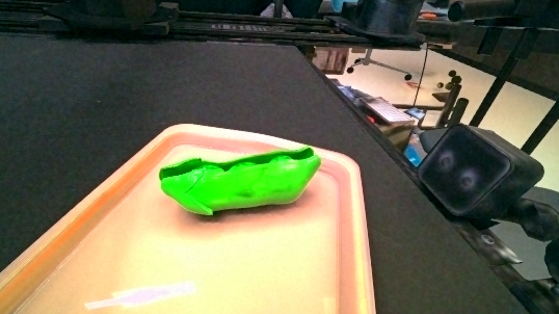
Am I right that the surface at (270, 263) is closer to the camera than the surface at (344, 202), or not? True or false? True.
Estimate the distance from the camera to the surface at (491, 298). Report lengths in inches. No need to be exact. 5
Depth reading at the surface at (113, 157) in inches? No need to be exact. 7
